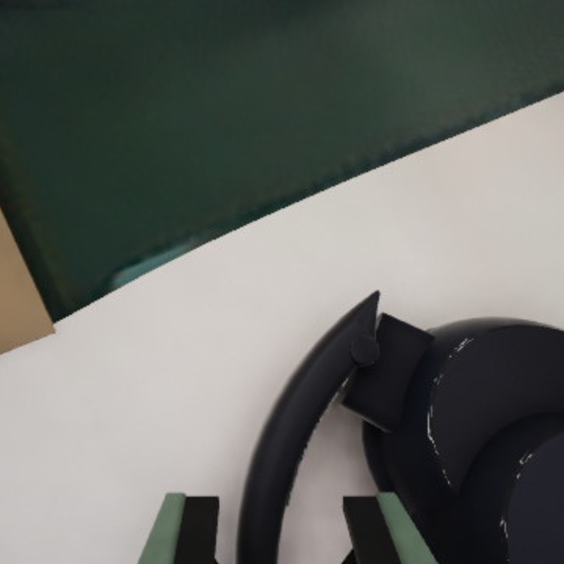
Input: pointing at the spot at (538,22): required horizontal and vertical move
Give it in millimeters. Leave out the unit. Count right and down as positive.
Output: [+113, -139]
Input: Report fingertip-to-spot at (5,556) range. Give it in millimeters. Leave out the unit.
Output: 82
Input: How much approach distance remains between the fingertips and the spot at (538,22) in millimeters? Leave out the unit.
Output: 146
